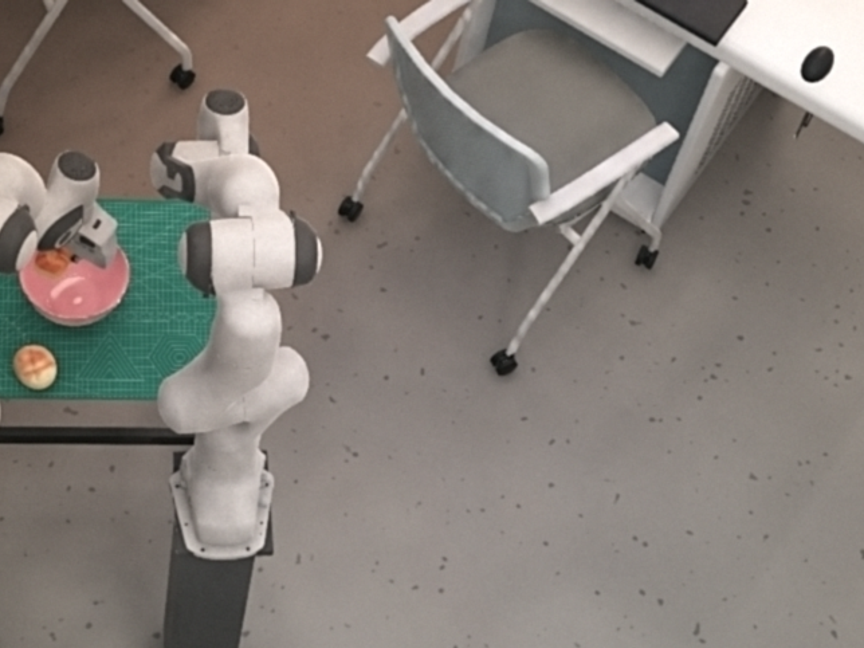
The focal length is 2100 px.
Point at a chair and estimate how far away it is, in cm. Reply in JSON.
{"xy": [537, 134], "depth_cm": 470.6}
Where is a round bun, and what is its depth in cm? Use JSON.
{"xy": [34, 362], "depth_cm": 385.3}
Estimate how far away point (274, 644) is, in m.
4.520
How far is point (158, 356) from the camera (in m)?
3.947
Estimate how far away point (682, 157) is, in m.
4.853
